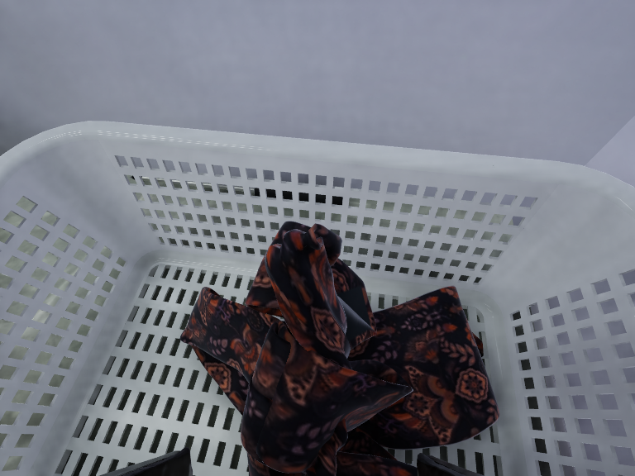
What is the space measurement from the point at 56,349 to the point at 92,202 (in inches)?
3.74

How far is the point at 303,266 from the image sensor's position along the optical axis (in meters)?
0.09

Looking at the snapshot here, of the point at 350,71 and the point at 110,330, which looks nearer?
the point at 350,71

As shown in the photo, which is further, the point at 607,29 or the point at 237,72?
the point at 237,72

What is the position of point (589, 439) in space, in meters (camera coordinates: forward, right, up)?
(0.146, 0.129, -0.095)

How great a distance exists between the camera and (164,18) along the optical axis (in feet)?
0.60

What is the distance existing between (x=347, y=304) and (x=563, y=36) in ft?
0.58

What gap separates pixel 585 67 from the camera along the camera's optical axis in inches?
6.69

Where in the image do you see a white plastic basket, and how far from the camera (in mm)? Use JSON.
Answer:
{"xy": [74, 179], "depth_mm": 195}

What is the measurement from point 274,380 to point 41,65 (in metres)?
0.28

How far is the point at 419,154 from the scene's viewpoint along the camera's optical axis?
167mm

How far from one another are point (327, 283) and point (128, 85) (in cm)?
22.8

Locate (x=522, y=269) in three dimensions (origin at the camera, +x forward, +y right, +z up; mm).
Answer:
(198, 132, -20)

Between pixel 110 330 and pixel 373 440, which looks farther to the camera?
pixel 110 330

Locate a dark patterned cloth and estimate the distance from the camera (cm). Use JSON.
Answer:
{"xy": [341, 382], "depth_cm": 10.0}

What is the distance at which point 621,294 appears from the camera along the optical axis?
148mm

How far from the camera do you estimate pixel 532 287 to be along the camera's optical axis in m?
0.20

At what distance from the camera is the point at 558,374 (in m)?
0.17

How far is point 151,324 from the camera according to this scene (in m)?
0.23
